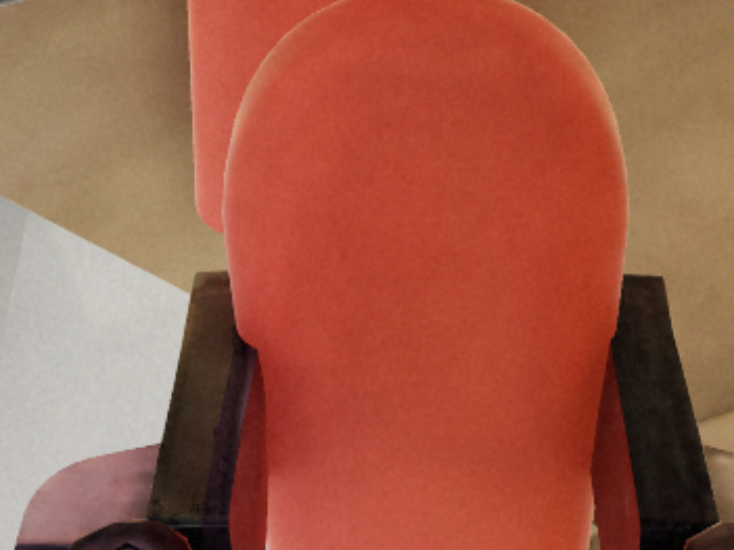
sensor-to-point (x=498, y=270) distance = 11.7 cm
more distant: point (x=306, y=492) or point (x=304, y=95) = Point (x=306, y=492)
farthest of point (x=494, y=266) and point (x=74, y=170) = Point (x=74, y=170)
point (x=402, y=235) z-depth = 11.4 cm
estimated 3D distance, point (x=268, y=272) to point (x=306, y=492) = 3.5 cm
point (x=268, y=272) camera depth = 11.9 cm
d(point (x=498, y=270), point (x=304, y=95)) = 2.4 cm
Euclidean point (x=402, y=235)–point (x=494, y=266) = 0.9 cm
